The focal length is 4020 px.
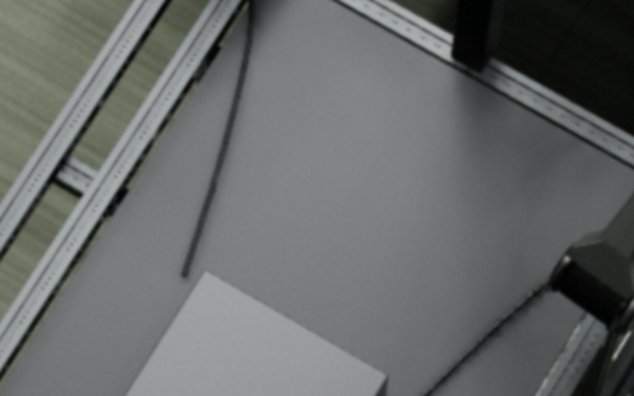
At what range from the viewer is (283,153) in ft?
14.485

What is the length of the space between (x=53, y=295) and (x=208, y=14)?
361 millimetres

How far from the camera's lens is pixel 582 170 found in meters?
4.415

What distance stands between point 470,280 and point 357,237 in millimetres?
132

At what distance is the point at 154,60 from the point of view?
5.250 meters

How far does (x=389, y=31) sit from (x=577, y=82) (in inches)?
31.25

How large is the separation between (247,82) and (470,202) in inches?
11.06

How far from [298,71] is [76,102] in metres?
0.248

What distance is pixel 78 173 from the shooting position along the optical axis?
4.415m

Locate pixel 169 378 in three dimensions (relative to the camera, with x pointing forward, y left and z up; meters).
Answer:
(4.257, 0.156, -0.191)

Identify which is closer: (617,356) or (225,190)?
(225,190)

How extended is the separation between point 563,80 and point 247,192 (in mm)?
931

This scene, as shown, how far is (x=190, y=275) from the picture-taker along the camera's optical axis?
4368mm

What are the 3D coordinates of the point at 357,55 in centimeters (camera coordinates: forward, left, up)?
(445.4, -4.5, 15.8)

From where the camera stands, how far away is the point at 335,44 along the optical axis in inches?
175.48

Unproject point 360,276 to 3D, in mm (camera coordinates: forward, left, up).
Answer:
(4371, -48, -85)

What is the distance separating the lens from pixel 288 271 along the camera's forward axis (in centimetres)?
437.1

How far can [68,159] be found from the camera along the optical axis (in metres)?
4.414

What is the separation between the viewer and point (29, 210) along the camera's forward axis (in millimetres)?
4383
